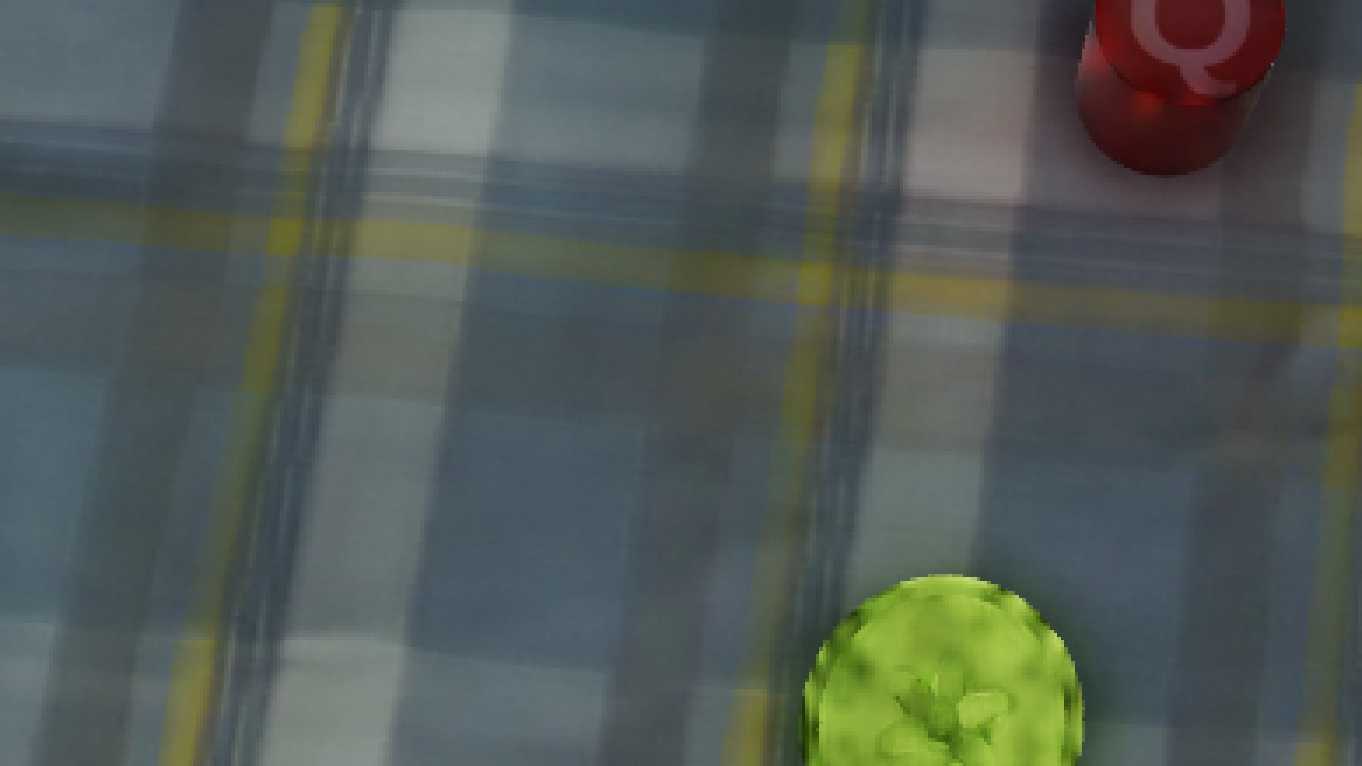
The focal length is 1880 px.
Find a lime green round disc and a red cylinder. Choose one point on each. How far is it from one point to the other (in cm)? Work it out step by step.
Lime green round disc: at (978, 722), depth ≈ 29.3 cm
Red cylinder: at (1171, 110), depth ≈ 28.9 cm
Offset across the image ≈ 9.9 cm
Depth offset = 29.3 - 28.9 = 0.4 cm
Total distance = √(offset across the image² + depth offset²) = √(9.9² + 0.4²) = 9.9 cm
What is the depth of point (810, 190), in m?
0.31
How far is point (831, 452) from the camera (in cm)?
30.7
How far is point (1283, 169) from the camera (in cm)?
31.5
